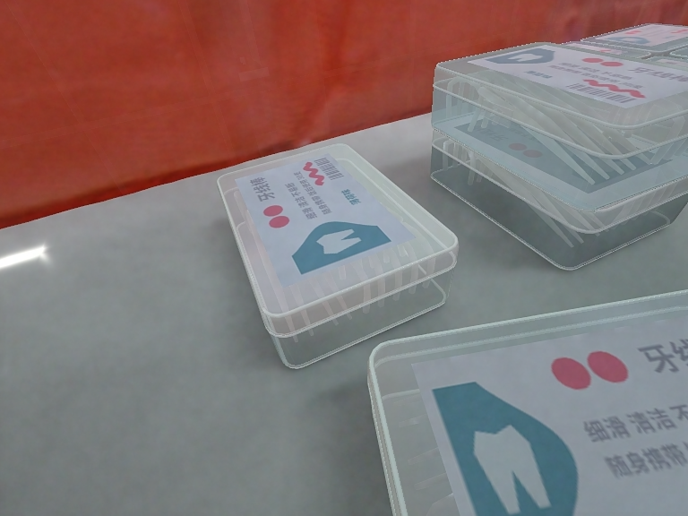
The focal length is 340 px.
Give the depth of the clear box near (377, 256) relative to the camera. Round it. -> 9 cm from the camera.
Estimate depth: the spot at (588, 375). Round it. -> Estimated at 6 cm.
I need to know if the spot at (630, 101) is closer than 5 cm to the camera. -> No.
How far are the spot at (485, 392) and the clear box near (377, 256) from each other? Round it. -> I'd say 4 cm.
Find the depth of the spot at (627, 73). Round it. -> 11 cm, roughly.
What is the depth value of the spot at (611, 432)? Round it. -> Looks like 5 cm.
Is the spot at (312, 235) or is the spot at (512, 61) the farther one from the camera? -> The spot at (512, 61) is more distant.
